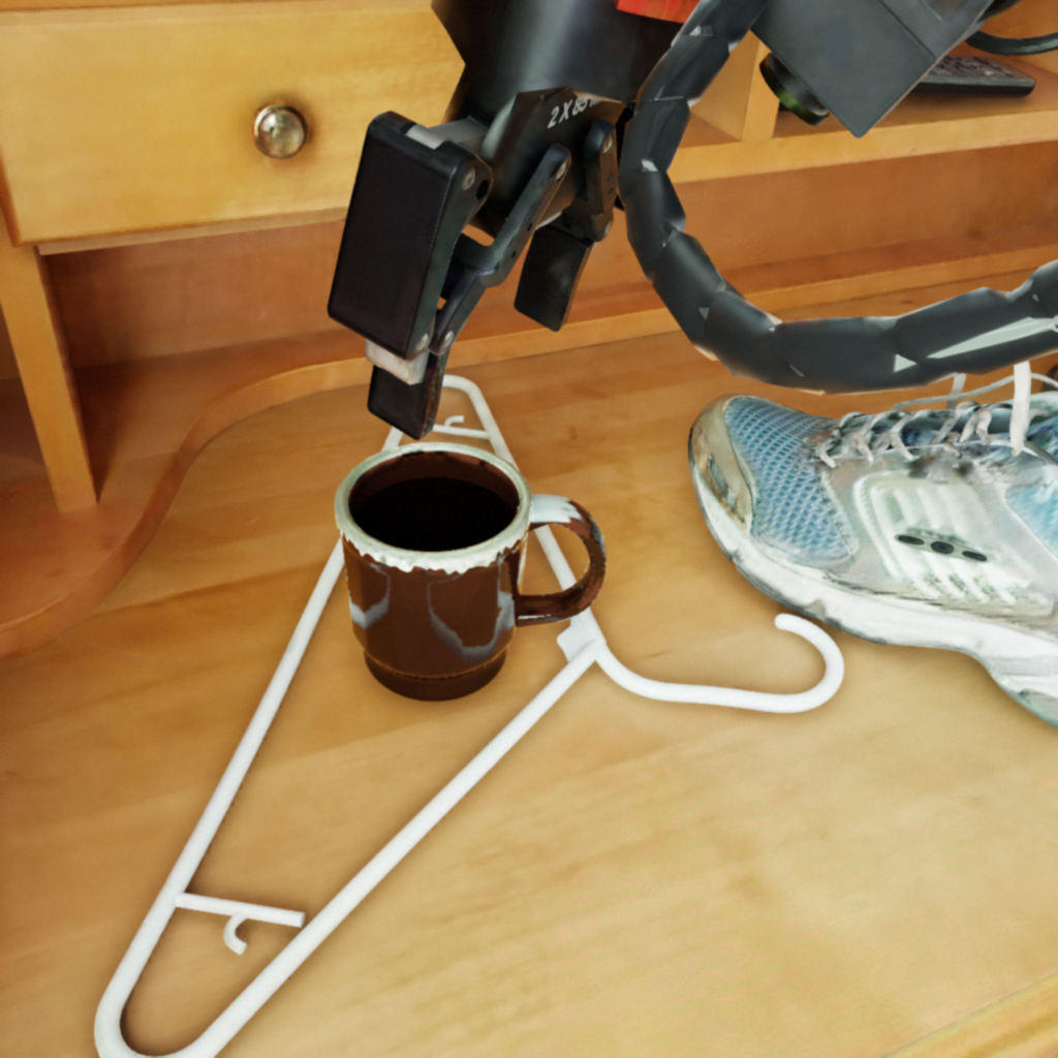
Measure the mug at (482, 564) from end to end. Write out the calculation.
True size ≈ 10.2 cm
Edge pixels: (347, 585), (605, 545)
Apparent size = sqrt((605 - 347)^2 + (585 - 545)^2) = 261 px
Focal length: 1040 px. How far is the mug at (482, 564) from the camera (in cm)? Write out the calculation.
Depth = focal length * true size / apparent size = 1040 * 10.2 / 261 = 40.6 cm
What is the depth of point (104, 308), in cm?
57.8
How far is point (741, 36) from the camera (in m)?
0.197
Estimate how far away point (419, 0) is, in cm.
40.4
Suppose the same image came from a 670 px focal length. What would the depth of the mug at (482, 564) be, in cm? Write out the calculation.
Depth = focal length * true size / apparent size = 670 * 10.2 / 261 = 26.2 cm
